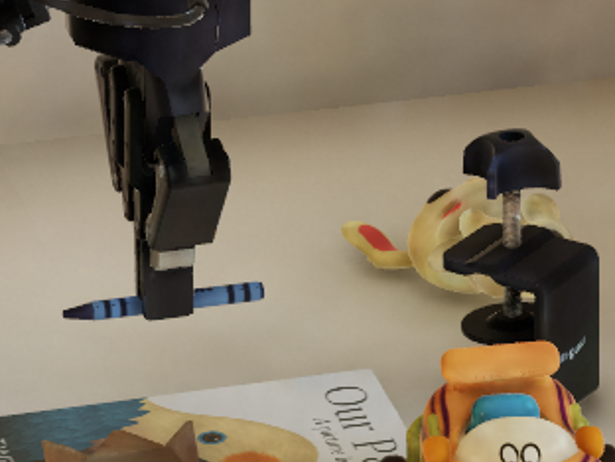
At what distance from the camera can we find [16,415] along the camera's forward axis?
2264 millimetres

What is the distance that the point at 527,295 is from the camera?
2349 millimetres

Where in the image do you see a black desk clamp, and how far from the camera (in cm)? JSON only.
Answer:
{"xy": [560, 289], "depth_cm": 224.9}

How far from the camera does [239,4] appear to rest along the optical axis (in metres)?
2.152

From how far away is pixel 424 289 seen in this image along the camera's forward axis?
2409 millimetres

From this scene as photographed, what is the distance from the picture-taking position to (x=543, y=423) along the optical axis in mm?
2108

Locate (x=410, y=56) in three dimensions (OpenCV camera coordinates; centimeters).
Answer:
(5.1, -8.6, 261.1)

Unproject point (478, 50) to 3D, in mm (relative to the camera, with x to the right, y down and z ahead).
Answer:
(84, -89, 2618)

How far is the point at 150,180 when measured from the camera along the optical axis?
7.143ft

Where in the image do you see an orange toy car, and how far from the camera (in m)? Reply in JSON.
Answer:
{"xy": [505, 415], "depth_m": 2.135}

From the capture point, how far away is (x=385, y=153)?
255.7 cm

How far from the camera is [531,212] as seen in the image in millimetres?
2368
